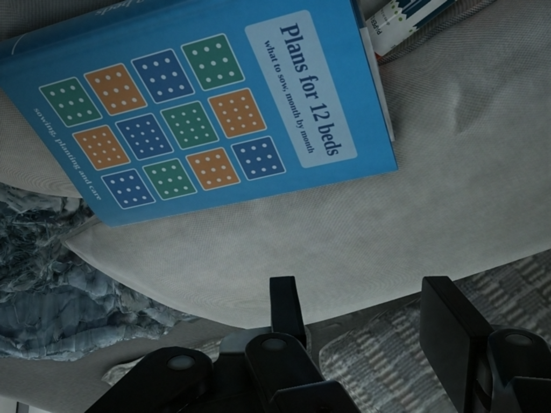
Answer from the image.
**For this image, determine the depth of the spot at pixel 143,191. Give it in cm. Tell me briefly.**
44.3 centimetres from the camera.

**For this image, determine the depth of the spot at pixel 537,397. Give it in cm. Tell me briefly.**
9.4 centimetres from the camera.

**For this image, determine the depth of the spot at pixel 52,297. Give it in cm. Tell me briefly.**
95.0 centimetres from the camera.

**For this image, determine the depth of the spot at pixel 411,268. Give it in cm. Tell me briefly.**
53.5 centimetres from the camera.

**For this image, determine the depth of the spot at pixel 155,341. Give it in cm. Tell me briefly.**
119.8 centimetres from the camera.

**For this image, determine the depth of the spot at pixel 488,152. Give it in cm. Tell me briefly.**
40.9 centimetres from the camera.

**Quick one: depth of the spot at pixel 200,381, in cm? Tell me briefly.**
Close to 10.8 centimetres.

